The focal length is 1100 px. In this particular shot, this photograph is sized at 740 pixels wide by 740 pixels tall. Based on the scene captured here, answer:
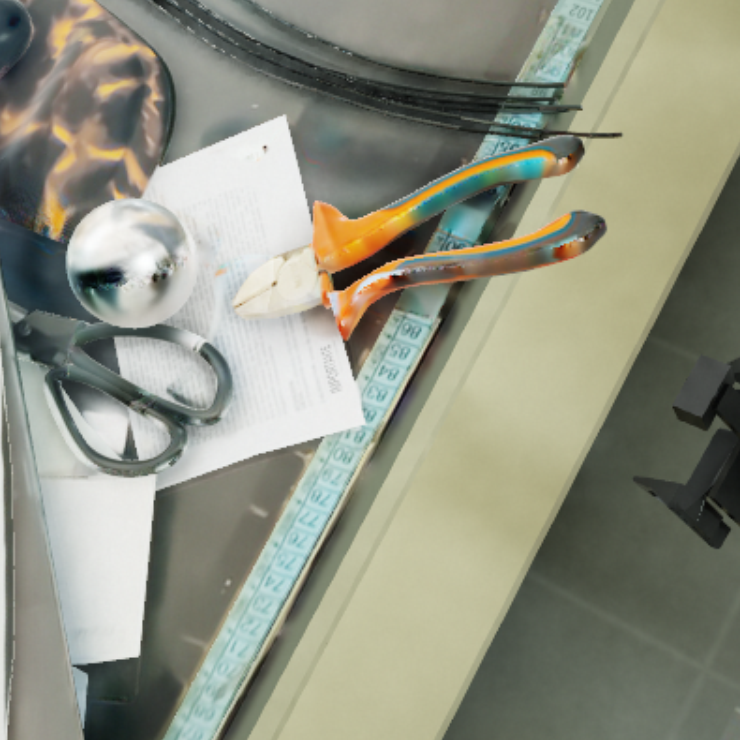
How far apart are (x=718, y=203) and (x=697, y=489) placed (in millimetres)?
833

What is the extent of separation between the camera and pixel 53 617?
449mm

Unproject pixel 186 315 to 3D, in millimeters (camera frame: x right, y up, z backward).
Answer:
(-83, 25, -496)

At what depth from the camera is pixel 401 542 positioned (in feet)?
4.813

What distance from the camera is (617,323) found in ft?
4.787

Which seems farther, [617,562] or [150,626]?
[617,562]

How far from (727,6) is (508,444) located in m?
0.682

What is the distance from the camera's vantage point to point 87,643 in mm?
460

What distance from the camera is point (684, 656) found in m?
1.399

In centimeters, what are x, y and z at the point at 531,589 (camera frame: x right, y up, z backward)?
(21.4, -29.1, -146.8)

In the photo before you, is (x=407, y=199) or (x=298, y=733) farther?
(x=298, y=733)

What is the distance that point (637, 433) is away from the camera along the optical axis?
58.19 inches

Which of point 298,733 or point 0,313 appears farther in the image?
point 298,733

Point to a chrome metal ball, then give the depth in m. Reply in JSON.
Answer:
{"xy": [135, 261], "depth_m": 0.450}

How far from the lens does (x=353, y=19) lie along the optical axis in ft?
1.676

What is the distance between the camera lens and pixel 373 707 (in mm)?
1427

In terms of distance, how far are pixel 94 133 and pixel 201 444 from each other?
156 millimetres

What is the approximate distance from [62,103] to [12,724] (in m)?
0.278
